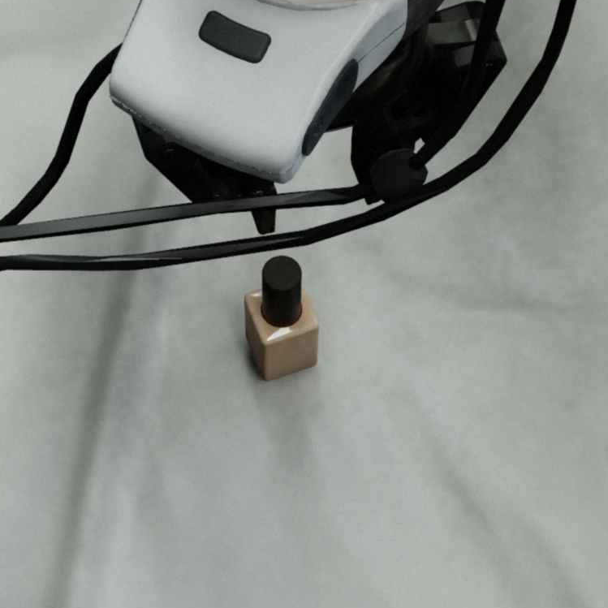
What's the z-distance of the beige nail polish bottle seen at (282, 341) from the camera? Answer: about 854 millimeters
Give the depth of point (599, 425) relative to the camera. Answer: about 883 millimeters
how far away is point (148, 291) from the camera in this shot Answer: about 900 millimeters
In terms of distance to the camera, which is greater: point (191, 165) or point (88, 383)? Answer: point (88, 383)
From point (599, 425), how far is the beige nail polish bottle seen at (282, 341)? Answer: about 151 millimeters
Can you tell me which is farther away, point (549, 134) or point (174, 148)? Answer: point (549, 134)
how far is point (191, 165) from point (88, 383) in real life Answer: about 198 millimeters
